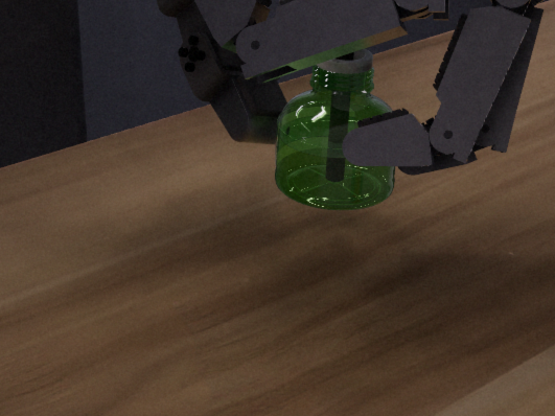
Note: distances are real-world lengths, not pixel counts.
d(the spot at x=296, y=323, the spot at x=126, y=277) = 68 mm.
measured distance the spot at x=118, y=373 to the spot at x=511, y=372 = 122 mm.
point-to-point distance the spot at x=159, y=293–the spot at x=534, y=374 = 131 mm.
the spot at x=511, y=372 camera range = 410 mm.
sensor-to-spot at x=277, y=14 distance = 411 mm.
